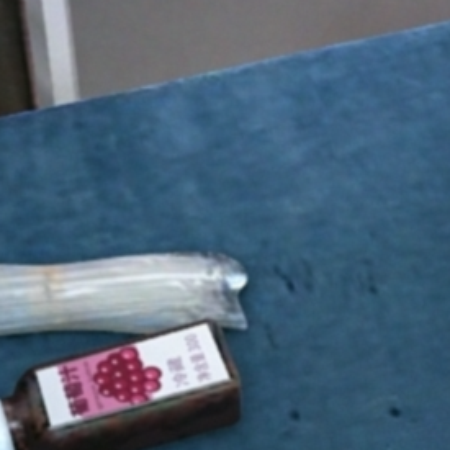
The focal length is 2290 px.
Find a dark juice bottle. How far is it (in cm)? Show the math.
Location: (82, 406)
Opposite edges: (10, 429), (236, 368)
Span in pixels = sqrt((236 - 10)^2 + (429 - 368)^2) = 234 px
Actual span: about 13.6 cm
Depth = focal length * actual span / span in pixels = 2290 * 13.6 / 234 = 133.1 cm
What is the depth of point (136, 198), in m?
1.482
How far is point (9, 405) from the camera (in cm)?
133.2
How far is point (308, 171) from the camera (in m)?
1.499
